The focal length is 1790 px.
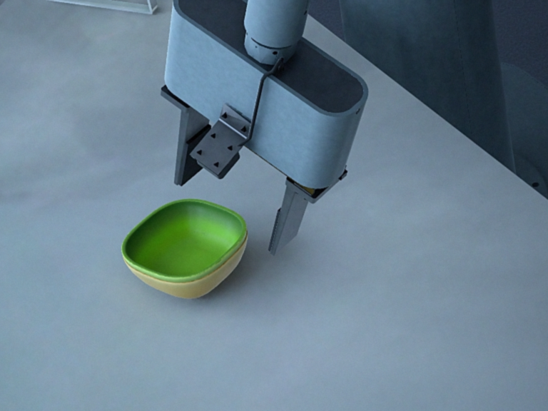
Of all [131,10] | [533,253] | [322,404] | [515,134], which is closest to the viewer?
[322,404]

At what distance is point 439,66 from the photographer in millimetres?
1918

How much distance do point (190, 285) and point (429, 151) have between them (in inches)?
10.83

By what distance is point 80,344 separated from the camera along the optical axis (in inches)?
56.99

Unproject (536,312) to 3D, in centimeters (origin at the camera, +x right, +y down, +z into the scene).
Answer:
(20.4, 8.3, 139.1)

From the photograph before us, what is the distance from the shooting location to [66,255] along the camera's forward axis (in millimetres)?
1544

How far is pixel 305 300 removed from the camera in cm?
144.6

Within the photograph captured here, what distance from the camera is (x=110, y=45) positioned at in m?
1.806

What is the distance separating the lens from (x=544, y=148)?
2205 millimetres

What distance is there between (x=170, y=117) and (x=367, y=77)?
7.45 inches

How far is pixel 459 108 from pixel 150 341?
2.093ft

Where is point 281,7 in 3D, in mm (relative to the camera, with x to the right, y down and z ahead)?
(5, -133, 1199)

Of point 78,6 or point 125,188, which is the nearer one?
point 125,188

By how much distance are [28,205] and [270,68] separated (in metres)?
0.436

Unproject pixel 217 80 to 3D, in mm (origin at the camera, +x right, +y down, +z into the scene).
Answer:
(-40, -90, 1280)

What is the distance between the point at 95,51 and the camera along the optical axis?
180.1 centimetres

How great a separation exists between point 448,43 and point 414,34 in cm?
4.0

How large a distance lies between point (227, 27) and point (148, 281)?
0.275 m

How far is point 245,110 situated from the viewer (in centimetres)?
128.1

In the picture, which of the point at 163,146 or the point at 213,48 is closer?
the point at 213,48

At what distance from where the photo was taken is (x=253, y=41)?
4.061 ft

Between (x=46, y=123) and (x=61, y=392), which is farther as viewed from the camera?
(x=46, y=123)

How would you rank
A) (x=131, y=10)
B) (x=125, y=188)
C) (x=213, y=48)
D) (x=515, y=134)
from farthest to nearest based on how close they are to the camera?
(x=515, y=134), (x=131, y=10), (x=125, y=188), (x=213, y=48)
